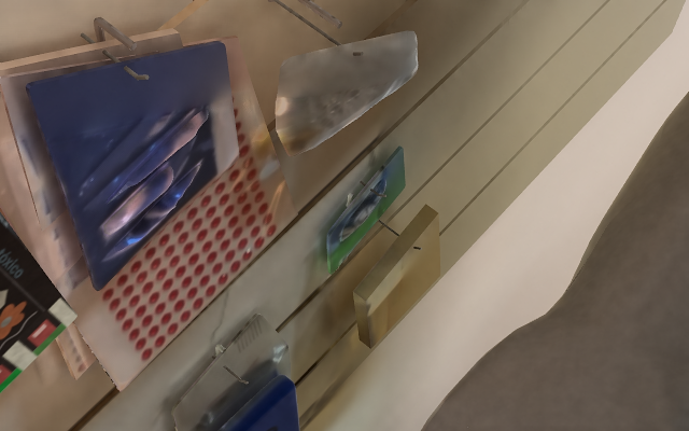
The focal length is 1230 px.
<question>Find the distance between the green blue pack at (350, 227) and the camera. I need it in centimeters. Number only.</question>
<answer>62.7</answer>
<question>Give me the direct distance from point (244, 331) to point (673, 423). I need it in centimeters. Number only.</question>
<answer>25.0</answer>
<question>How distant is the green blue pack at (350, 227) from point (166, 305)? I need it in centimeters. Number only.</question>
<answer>17.8</answer>
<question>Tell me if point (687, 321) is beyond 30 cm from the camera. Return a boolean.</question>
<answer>True</answer>
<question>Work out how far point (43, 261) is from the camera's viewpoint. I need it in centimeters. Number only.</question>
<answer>39.1</answer>
